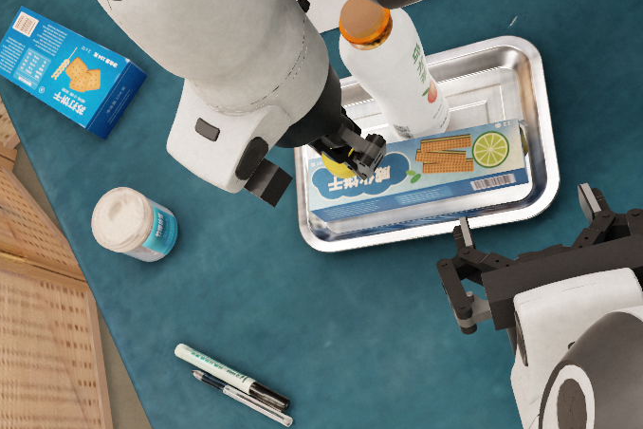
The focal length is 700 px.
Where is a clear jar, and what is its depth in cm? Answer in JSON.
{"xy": [157, 237], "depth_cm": 79.6}
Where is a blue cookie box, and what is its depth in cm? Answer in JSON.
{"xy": [413, 163], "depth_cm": 67.6}
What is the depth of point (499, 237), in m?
0.678
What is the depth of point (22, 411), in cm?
140.5
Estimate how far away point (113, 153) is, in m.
0.895
